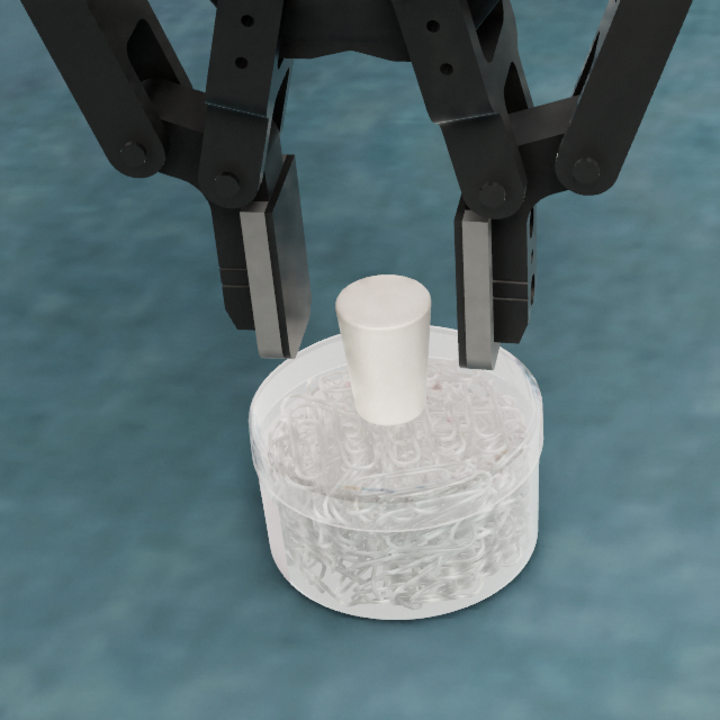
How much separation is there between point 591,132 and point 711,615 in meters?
0.117

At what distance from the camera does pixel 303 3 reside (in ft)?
1.564

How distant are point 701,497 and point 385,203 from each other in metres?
0.148

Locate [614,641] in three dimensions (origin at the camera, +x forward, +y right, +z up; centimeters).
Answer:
(53.5, 5.3, -5.8)

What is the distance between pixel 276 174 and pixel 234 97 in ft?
0.108

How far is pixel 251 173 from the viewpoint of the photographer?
499 mm

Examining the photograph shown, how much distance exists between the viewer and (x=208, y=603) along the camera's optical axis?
1.818ft

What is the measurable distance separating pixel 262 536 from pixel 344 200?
5.49 inches

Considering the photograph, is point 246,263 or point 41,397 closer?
point 246,263

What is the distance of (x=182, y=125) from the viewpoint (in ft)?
1.648

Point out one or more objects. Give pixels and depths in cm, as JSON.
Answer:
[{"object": "white cap", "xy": [393, 347], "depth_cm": 52.6}, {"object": "clear jar", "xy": [367, 560], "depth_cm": 53.4}]

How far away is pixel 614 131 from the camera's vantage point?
47.9 cm

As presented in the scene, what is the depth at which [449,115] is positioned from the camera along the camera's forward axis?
0.478 meters

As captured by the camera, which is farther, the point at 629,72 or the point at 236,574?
the point at 236,574

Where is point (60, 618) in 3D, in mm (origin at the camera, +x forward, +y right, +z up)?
(554, -64, -55)

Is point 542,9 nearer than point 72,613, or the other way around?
point 72,613

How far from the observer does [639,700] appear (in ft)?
1.708

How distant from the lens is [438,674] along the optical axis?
0.531 meters
